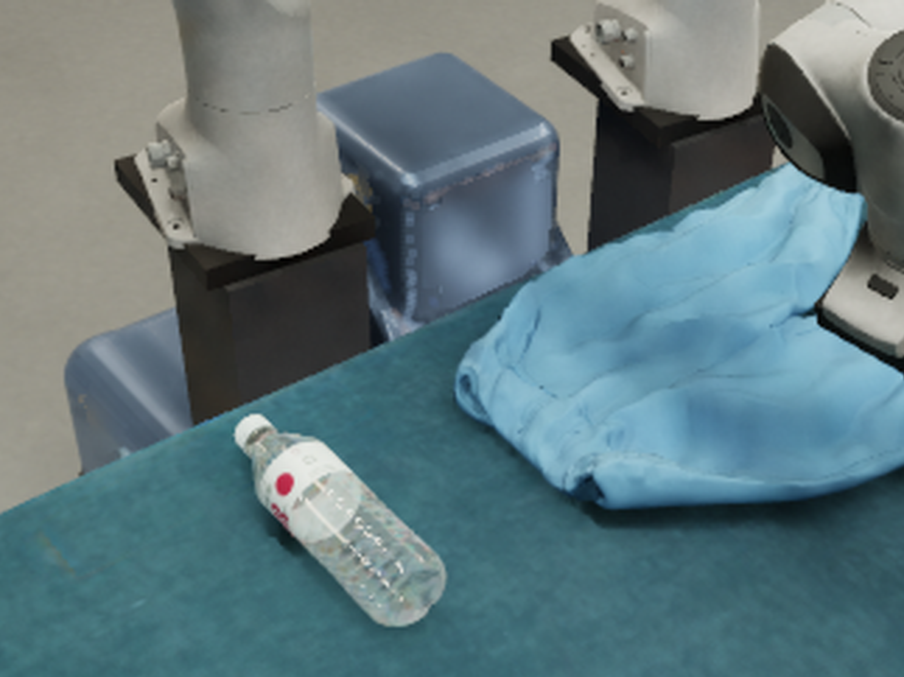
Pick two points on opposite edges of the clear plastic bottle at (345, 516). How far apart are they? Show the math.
Real span ≈ 6.1 cm
Endpoints: (311, 552), (370, 492)
Span in the image = sqrt((370 - 311)^2 + (552 - 492)^2) = 84 px
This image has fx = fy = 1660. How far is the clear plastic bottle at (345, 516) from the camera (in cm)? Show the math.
Distance from the camera = focal length * real span / span in the image = 1660 * 6.1 / 84 = 120.5 cm
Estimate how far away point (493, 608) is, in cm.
122.8
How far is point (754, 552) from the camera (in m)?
1.289
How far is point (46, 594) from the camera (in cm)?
120.7
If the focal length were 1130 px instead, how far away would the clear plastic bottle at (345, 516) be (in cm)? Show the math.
Distance from the camera = focal length * real span / span in the image = 1130 * 6.1 / 84 = 82.1 cm
